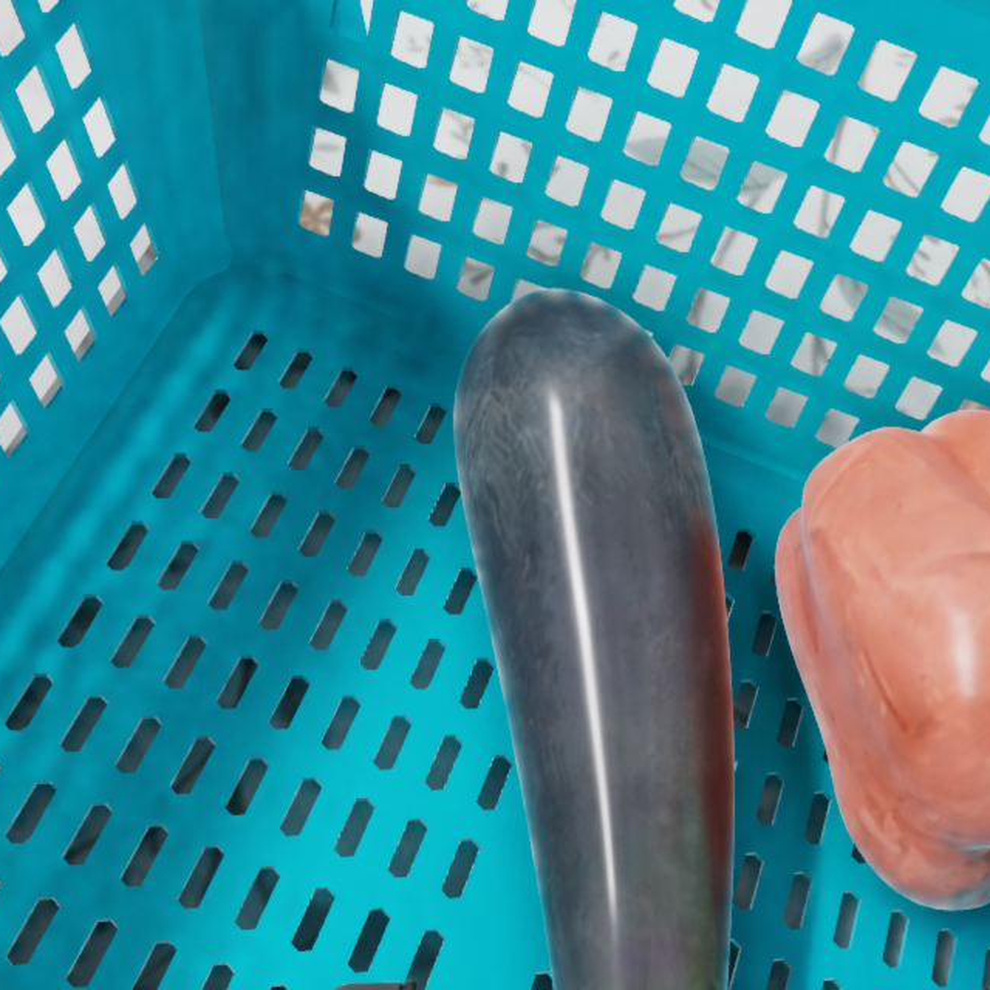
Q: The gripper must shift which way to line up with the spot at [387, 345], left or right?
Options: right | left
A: left
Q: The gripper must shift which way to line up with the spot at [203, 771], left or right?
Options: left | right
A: left
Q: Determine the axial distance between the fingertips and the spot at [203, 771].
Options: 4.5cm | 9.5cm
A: 9.5cm
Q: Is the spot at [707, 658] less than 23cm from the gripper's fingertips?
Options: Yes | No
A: Yes
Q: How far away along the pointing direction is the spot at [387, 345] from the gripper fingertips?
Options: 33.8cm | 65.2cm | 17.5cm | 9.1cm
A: 17.5cm
